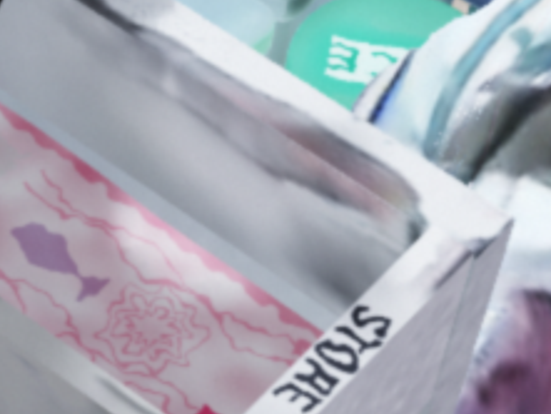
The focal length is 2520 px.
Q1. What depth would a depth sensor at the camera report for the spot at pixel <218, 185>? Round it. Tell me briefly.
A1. Roughly 29 inches from the viewpoint.

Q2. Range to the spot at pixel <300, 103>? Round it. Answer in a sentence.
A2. I'd estimate 28 inches.

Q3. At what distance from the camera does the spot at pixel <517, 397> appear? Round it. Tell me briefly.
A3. 31 inches, roughly.

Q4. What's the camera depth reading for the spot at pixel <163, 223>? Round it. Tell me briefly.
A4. About 29 inches.

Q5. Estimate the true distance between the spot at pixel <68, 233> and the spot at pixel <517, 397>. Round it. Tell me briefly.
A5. Roughly 6 inches.

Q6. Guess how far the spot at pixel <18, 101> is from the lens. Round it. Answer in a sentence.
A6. It's roughly 30 inches from the lens.

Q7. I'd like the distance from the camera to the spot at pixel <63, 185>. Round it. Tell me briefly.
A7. Looks like 29 inches.

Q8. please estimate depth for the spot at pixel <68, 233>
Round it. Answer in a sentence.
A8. The camera is 29 inches from the spot at pixel <68, 233>.

